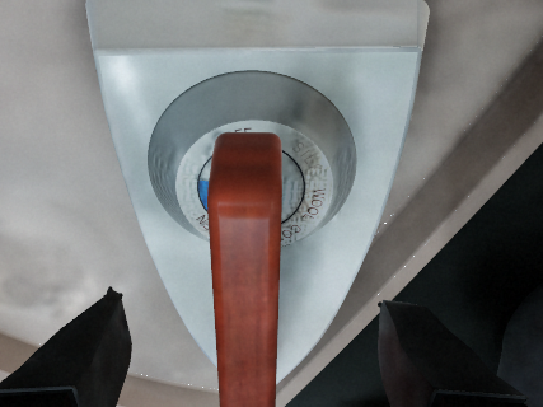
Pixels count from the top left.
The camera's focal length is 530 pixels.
How far from the camera would you say point (322,80) is?
Maybe 11.0 cm.
If you measured straight from point (17,307) to point (186,210) with a ruler, what would you get?
Approximately 10.1 cm.
Let me know the depth of point (144,293).
I'd estimate 18.0 cm.
So which is further, point (186,210) or point (17,307)?
Point (17,307) is farther.
Depth of point (326,373) from the viewer?
Somewhere near 21.1 cm.
Estimate the distance that separates point (444,176) and point (144,293).
About 10.3 cm.
